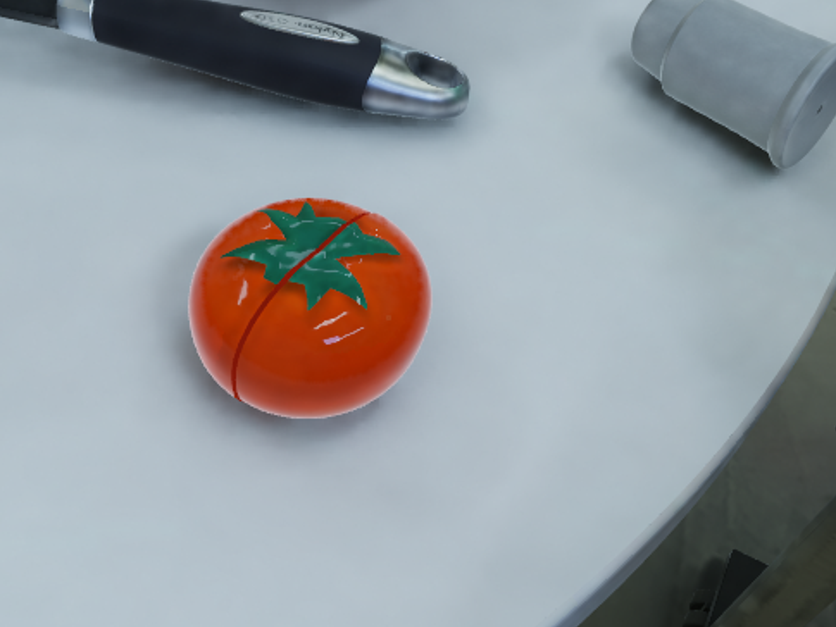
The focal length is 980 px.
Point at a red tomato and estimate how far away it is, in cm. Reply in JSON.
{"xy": [292, 347], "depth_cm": 21.5}
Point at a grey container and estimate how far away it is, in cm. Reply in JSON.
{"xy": [788, 92], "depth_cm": 31.1}
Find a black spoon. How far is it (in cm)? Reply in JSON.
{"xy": [247, 35], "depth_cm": 30.5}
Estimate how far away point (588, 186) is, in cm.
32.1
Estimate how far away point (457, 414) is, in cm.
25.8
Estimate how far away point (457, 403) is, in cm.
26.0
